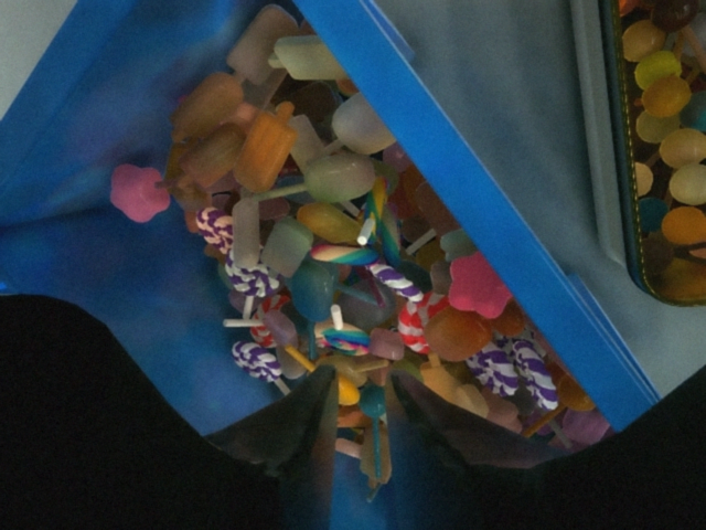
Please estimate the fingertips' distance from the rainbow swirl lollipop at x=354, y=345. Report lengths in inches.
2 in
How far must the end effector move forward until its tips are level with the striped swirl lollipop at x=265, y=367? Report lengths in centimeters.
5 cm
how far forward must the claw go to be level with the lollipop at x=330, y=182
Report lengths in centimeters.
6 cm
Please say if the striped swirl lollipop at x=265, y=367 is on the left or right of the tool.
Left
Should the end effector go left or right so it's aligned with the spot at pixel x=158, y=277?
Left
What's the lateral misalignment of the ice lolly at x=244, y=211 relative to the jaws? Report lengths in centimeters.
Left by 4 cm
